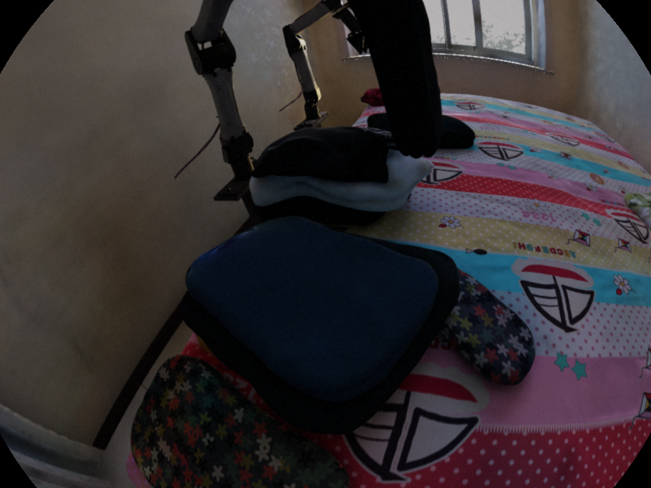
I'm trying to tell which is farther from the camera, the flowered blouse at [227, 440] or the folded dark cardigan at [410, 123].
The folded dark cardigan.

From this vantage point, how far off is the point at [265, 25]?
117.8 centimeters.

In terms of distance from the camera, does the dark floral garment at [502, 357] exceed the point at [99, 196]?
Nope.

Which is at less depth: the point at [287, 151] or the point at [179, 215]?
The point at [287, 151].

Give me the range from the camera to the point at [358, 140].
41.6 centimeters.

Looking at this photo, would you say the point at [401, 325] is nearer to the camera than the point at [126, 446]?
Yep.

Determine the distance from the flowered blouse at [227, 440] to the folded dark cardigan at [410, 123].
44.2 centimeters.

